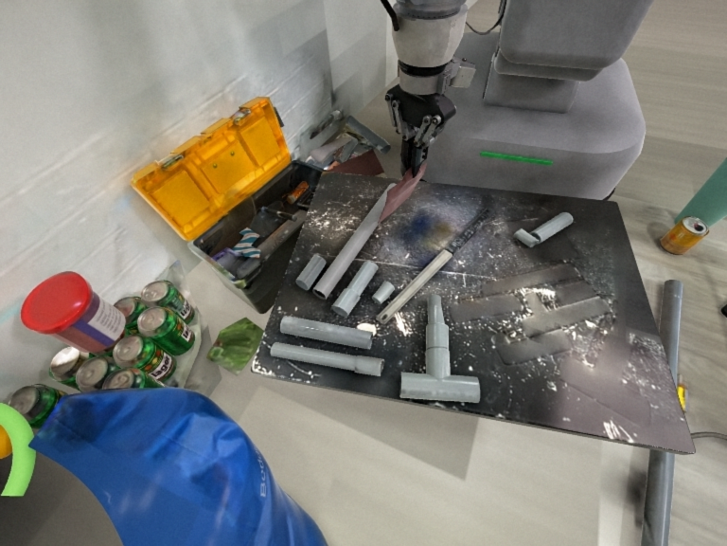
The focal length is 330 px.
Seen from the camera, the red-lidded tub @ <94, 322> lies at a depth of 568 mm.
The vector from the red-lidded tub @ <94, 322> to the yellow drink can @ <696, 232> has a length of 1302 mm.
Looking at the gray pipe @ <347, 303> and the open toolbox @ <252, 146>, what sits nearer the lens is the gray pipe.
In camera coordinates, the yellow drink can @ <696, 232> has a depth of 812 mm.
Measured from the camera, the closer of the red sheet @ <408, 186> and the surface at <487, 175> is the red sheet @ <408, 186>.
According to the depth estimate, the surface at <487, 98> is 799 mm from the camera.
